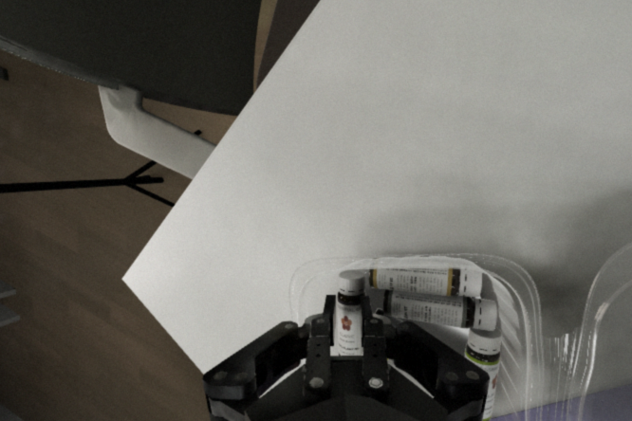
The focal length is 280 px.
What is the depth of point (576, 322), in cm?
19.7
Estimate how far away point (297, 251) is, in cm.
25.0
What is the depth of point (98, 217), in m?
1.414
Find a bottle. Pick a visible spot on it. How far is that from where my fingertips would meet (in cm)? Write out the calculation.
Where the fingertips would meet: pixel (347, 307), depth ≈ 22.0 cm
Bottle: pixel (417, 307), depth ≈ 20.3 cm
Forward = object depth - fingertip depth = 20.3 - 22.0 = -1.7 cm
Right of the fingertips ≈ 5.1 cm
Down from the fingertips ≈ -0.3 cm
Distance = √(forward² + right² + down²) = √((-1.7)² + 5.1² + (-0.3)²) = 5.4 cm
